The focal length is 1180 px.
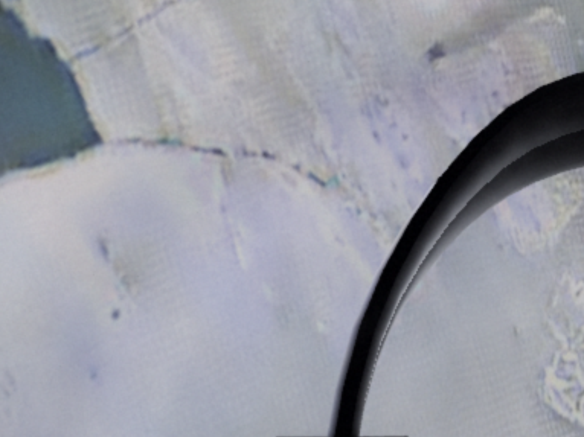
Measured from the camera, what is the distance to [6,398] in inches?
7.43

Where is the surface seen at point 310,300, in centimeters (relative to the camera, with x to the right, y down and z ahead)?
(0.3, 1.6, 22.1)

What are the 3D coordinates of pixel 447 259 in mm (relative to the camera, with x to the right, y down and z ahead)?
(32, 8, 240)

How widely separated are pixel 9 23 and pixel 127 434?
0.071 metres

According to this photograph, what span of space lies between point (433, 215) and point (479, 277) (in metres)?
0.089

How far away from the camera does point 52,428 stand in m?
0.194

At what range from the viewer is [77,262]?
0.194m

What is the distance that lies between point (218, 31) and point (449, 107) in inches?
2.18

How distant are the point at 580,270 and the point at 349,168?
7.1cm

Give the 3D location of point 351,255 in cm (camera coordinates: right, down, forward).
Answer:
(1.1, 0.7, 22.6)

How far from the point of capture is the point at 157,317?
0.666 feet

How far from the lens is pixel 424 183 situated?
9.25 inches

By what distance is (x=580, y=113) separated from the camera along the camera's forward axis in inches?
7.31

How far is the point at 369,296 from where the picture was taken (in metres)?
0.155

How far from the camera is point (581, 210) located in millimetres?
262

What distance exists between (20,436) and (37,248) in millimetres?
31

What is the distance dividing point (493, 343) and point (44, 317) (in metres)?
0.102

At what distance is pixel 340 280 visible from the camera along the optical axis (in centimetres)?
22.5
